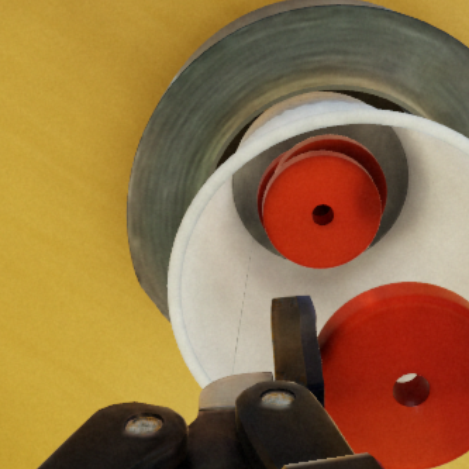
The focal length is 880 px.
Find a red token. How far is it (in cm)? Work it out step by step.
Location: (335, 176)
Edges: (262, 209), (381, 209)
Size in the image = 381 - 262 = 119 px
True size: about 3.7 cm
Distance = focal length * true size / size in the image = 880 * 3.7 / 119 = 27.4 cm
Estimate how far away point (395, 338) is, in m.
0.161
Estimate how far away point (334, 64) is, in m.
0.251
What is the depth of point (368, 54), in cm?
25.0
